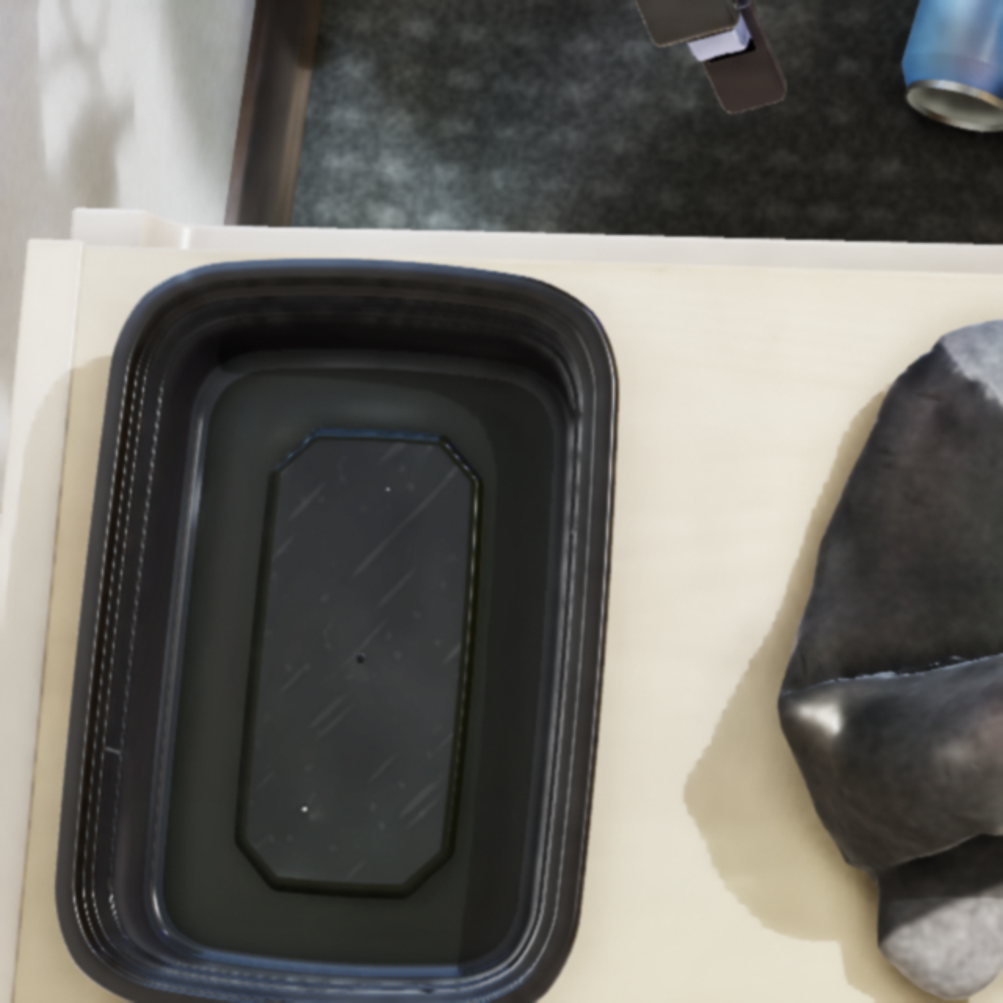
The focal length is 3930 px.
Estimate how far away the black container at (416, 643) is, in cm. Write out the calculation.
Physical size ≈ 15.3 cm
Endpoints: (79, 615), (604, 659)
Size in the image = √((604 - 79)² + (659 - 615)²) = 527 px
Depth = focal length · physical size / size in the image = 3930 · 15.3 / 527 = 114.1 cm
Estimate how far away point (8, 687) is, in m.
1.18
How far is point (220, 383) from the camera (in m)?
1.19
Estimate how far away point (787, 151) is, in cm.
195.6
